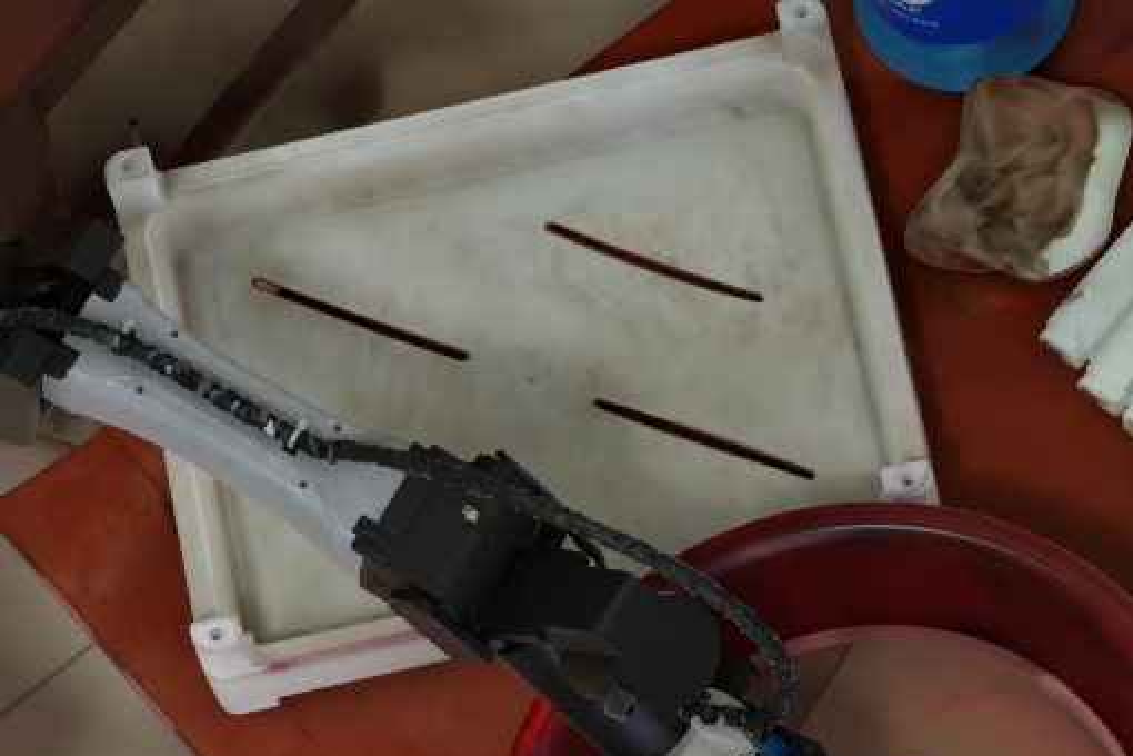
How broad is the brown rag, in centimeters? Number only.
9

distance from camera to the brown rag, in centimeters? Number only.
344

